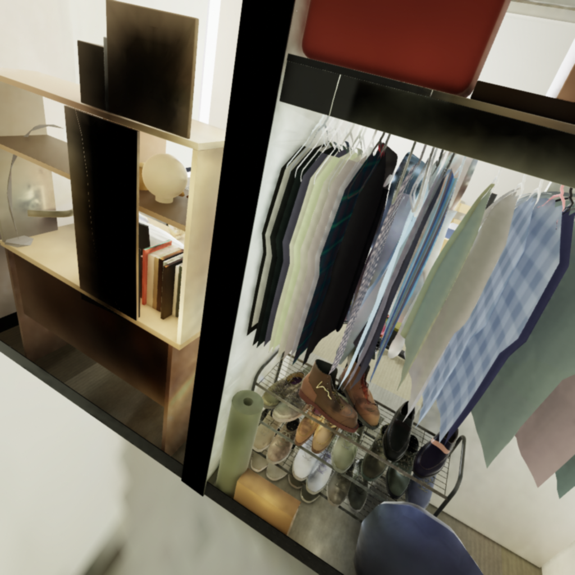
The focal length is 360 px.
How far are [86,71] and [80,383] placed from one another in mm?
1656

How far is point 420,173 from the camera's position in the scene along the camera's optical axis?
110.3 cm

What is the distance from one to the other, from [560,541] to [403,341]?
119.6 cm

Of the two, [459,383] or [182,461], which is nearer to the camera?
[459,383]

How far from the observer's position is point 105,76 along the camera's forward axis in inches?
42.91

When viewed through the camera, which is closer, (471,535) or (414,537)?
(414,537)

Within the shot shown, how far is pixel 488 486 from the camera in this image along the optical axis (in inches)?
67.13

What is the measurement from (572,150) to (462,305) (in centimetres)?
45.9

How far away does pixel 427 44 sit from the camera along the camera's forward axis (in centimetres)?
71.2

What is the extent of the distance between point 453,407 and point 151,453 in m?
1.432

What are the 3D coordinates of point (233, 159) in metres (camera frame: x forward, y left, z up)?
(0.971, 0.144, 0.344)

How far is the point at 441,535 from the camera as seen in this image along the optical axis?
123.3cm

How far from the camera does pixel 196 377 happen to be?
139.3 centimetres

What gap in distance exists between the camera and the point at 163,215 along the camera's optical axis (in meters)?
1.188

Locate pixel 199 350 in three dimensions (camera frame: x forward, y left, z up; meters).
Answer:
(1.327, 0.324, -0.229)

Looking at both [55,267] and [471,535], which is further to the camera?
[471,535]

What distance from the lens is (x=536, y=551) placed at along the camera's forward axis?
5.638ft
